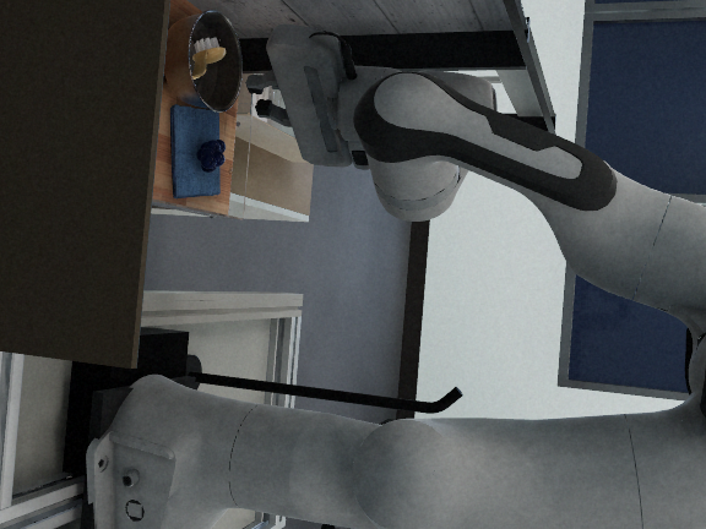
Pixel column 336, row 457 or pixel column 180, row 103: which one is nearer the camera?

Pixel column 336, row 457.

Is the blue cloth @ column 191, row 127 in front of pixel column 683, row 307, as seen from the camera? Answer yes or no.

No.

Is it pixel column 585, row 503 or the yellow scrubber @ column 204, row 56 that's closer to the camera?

Pixel column 585, row 503.

